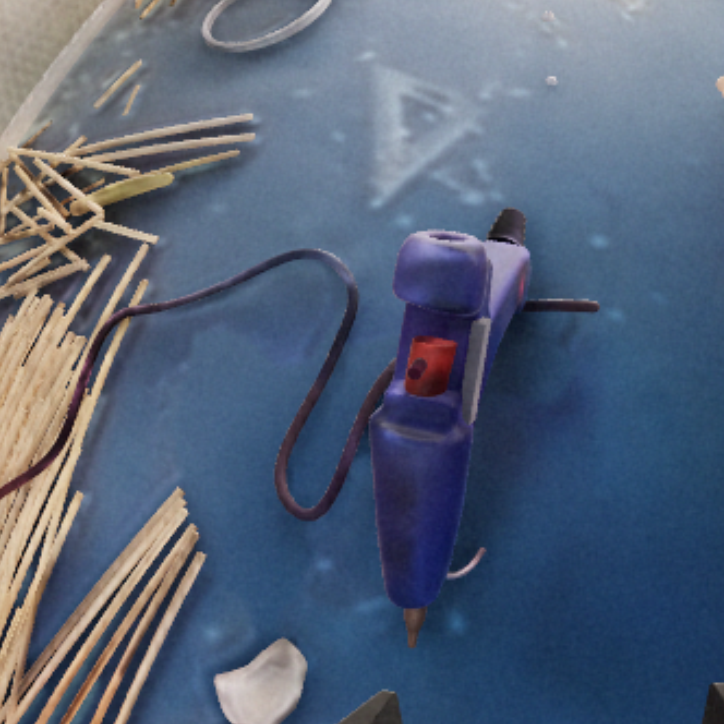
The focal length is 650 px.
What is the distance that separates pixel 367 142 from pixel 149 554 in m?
0.206

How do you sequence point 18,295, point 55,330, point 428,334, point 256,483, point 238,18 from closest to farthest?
point 428,334 < point 256,483 < point 55,330 < point 18,295 < point 238,18

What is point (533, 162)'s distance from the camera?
0.278 meters

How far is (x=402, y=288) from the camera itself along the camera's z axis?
152mm

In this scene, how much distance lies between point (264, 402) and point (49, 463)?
101 mm

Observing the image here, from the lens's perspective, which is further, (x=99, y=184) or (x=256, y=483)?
(x=99, y=184)

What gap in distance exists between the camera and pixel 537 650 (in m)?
0.189

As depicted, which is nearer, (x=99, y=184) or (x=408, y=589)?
(x=408, y=589)

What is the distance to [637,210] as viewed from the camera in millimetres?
255

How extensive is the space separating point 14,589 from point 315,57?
0.305 meters

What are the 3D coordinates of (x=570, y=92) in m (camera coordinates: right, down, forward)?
(0.093, -0.138, 0.295)

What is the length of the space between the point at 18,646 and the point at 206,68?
12.68 inches

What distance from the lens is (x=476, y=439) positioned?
8.92 inches

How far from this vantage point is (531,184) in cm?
27.2

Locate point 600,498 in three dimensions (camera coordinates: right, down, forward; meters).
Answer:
(0.081, 0.046, 0.206)

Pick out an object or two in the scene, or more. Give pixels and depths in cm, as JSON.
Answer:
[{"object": "hot glue gun", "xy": [467, 284], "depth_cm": 14.8}, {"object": "short loose sticks", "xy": [25, 286], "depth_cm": 32.0}, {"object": "glue gun cord", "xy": [323, 380], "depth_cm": 24.6}]

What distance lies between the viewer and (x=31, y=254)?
326mm

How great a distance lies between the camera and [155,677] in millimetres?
218
